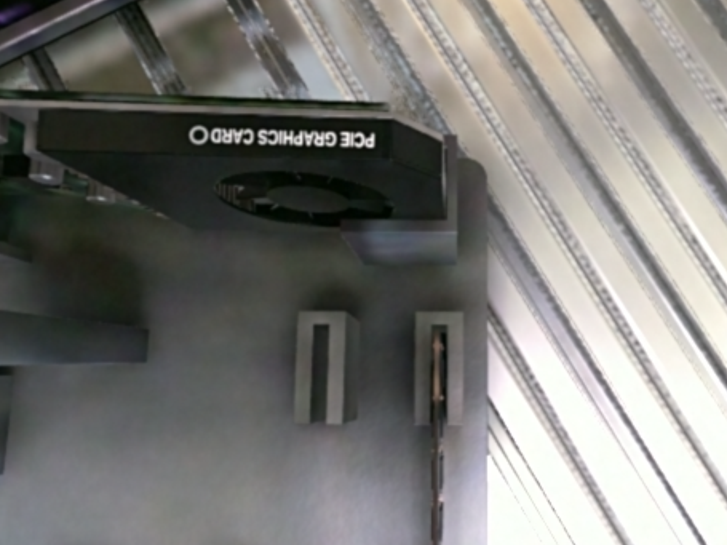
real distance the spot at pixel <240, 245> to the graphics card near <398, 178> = 9 centimeters
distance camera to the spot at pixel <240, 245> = 19 centimeters
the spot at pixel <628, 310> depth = 16 centimeters
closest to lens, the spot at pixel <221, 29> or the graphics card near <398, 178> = The graphics card near <398, 178>
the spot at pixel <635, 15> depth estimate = 19 centimeters
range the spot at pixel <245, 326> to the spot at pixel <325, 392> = 4 centimeters
